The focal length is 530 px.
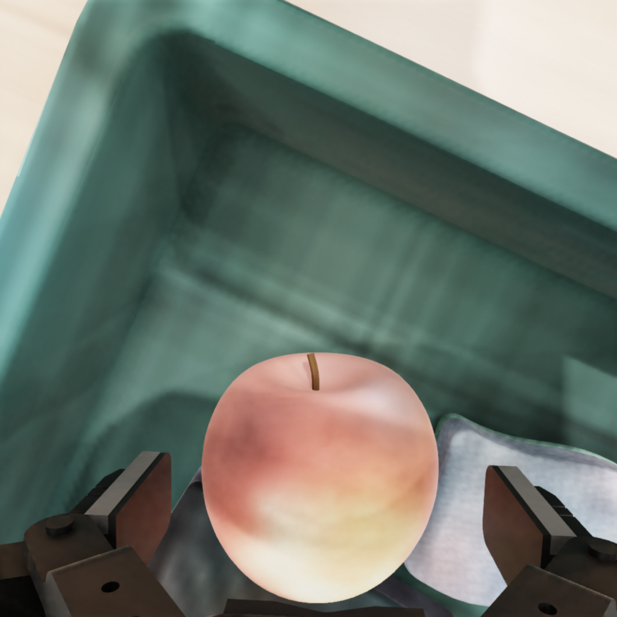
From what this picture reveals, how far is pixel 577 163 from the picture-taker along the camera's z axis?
0.396ft

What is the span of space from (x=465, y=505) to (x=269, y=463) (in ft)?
0.278

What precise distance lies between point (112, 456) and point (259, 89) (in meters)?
0.151

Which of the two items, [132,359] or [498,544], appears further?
[132,359]

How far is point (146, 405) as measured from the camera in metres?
0.207

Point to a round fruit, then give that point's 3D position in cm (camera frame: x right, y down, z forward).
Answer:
[356, 455], at (1.2, 3.8, 13.7)

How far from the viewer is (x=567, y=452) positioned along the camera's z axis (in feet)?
0.630

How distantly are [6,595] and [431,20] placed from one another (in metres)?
0.211

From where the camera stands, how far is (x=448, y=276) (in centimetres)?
19.9

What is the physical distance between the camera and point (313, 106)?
5.30 inches

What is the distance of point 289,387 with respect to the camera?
0.154m

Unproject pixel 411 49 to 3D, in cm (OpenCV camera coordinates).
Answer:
(3.8, -9.6, 19.5)

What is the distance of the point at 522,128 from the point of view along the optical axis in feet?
0.395

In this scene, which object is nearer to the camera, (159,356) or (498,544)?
(498,544)

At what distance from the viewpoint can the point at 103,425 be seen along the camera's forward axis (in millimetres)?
208

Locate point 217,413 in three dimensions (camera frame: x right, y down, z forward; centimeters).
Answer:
(-2.7, 3.1, 15.8)

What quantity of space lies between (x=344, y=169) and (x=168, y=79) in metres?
0.067
